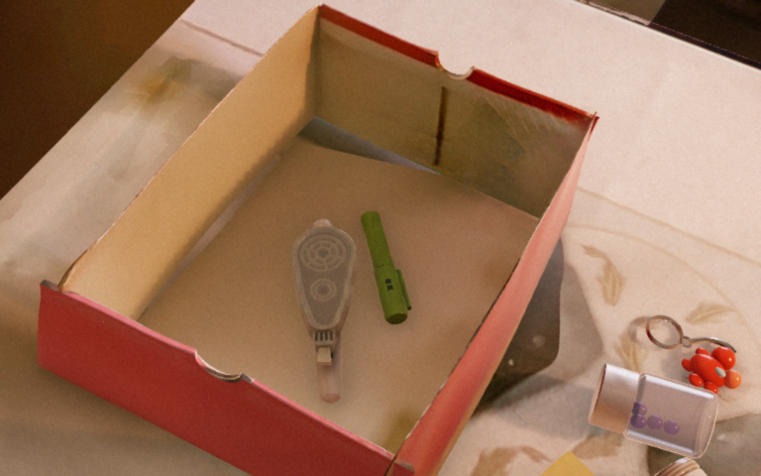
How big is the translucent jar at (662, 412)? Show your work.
Actual size ≈ 4.6 cm
Opposite edges: (633, 404), (713, 428)
Size in pixels = √((713 − 633)² + (428 − 404)²) = 84 px
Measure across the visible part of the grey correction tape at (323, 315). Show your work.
Actual size ≈ 3.4 cm
Opposite edges: (297, 297), (351, 293)
Size in pixels = √((351 − 297)² + (297 − 293)²) = 54 px
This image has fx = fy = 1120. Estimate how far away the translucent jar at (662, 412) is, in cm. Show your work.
Depth = focal length × actual size / size in pixels = 1120 × 4.6 / 84 = 61.3 cm
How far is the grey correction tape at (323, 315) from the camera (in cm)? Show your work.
Depth = focal length × actual size / size in pixels = 1120 × 3.4 / 54 = 70.5 cm
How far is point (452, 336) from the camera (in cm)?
71.4
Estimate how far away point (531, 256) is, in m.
0.660
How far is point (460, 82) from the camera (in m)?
0.724
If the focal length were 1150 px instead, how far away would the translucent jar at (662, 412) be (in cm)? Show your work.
Depth = focal length × actual size / size in pixels = 1150 × 4.6 / 84 = 63.0 cm
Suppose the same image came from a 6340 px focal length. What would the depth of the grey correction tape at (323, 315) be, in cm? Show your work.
Depth = focal length × actual size / size in pixels = 6340 × 3.4 / 54 = 399.2 cm
